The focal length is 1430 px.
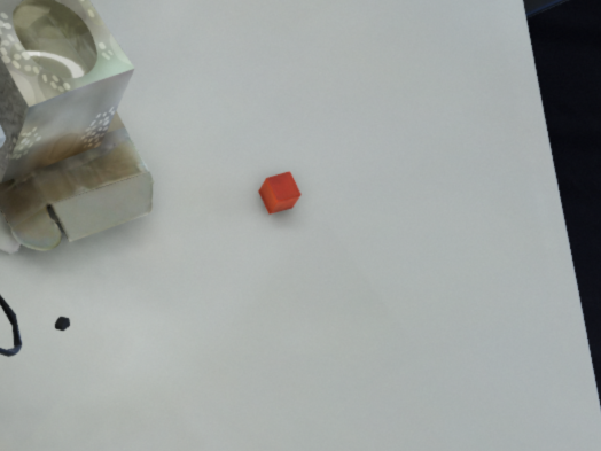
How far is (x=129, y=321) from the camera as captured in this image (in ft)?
4.483

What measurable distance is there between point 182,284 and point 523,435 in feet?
1.244

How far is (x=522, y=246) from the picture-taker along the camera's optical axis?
1.573 meters

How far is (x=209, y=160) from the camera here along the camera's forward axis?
1.485 meters

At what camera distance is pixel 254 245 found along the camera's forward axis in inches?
57.29

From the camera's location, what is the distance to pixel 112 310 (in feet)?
4.483

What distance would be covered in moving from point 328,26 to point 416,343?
0.391 m

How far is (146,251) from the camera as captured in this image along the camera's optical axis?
140.8cm

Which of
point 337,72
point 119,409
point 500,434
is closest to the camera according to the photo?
point 119,409

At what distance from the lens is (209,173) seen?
58.15 inches

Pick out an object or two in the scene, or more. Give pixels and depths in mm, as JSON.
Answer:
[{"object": "cardboard mailing box", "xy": [119, 196], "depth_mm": 1376}]

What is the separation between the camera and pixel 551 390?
4.911 feet

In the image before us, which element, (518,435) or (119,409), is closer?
(119,409)

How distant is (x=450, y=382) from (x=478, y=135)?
31.4 centimetres

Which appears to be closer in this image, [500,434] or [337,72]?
[500,434]

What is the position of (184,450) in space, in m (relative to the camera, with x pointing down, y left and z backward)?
(0.208, 0.108, -1.325)

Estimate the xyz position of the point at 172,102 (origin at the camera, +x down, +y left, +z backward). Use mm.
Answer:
(-129, 134, -1503)

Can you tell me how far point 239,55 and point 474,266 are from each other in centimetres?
34.3
